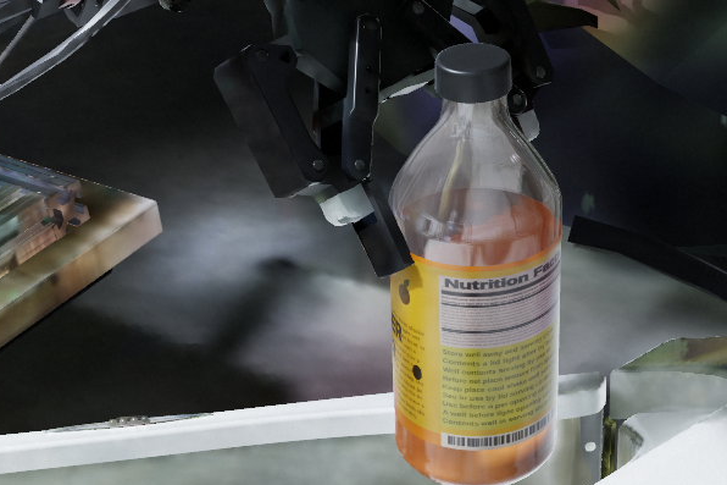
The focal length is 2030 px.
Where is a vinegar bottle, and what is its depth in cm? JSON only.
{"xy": [461, 303], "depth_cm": 80.0}
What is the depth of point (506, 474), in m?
0.846
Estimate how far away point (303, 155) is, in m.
0.778
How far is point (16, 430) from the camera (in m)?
2.587
